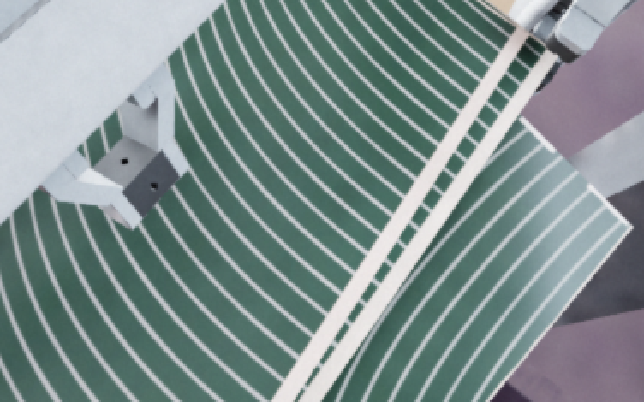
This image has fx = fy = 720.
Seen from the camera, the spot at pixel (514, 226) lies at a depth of 33 centimetres.
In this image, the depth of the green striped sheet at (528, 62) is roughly 35 centimetres.
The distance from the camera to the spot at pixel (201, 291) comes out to 29 centimetres.
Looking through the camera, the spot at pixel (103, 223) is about 29 centimetres away.
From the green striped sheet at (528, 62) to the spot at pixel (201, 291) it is 19 centimetres.
